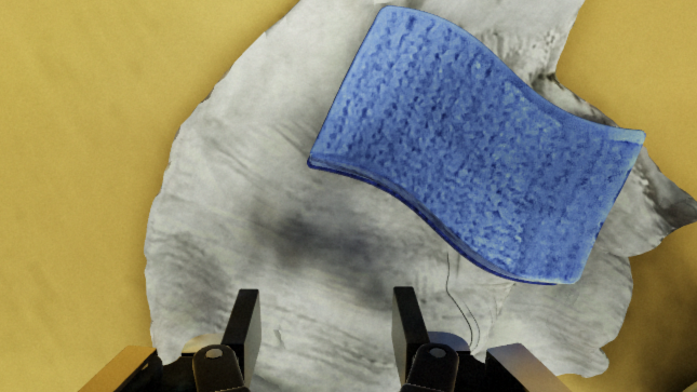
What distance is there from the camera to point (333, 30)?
233 millimetres

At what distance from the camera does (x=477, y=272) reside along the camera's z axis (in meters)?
0.23

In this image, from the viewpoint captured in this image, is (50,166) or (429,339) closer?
(429,339)

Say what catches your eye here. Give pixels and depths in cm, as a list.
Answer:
- blue sponge (466, 153): 20.2 cm

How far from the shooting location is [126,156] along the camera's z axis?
24.2cm

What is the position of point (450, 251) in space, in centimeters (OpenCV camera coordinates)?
(4.1, 2.2, 22.6)

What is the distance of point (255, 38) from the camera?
0.819 ft

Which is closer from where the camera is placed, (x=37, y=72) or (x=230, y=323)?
(x=230, y=323)

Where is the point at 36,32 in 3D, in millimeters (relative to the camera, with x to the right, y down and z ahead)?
(-143, -75, 246)

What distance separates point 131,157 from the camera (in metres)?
0.24

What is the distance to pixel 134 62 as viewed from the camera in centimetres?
24.6

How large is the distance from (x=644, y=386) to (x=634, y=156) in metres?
0.10

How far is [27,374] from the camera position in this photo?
23.1cm

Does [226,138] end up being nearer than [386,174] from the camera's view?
No

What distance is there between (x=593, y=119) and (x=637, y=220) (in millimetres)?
44

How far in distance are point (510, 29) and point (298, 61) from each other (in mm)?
90

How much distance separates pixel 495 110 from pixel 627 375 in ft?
0.43

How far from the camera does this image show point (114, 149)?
24.2 centimetres
